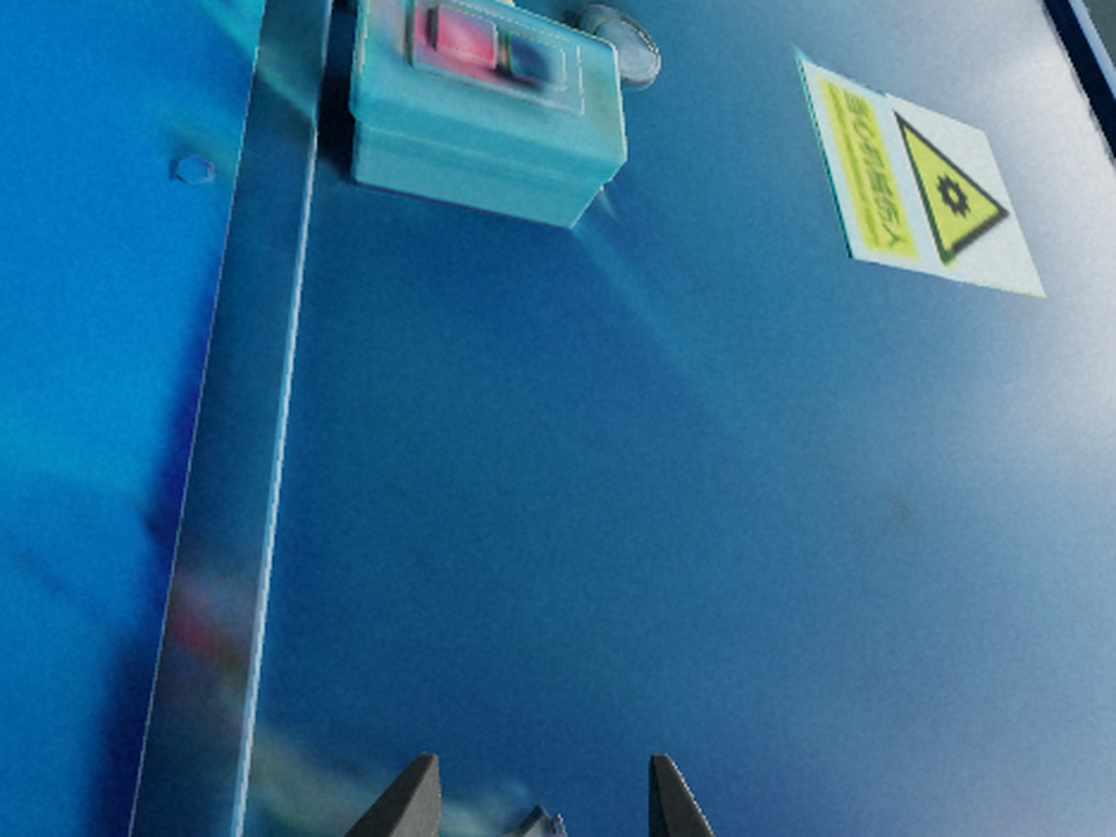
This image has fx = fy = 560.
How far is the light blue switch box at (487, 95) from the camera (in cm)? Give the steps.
Real span ≈ 9.4 cm
Opposite edges: (353, 70), (624, 121)
Span in the image = √((624 - 353)² + (121 - 70)²) = 276 px
Depth = focal length × real span / span in the image = 560 × 9.4 / 276 = 19.1 cm
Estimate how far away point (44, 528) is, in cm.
12.9
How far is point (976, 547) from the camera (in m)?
0.297
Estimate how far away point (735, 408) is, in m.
0.257
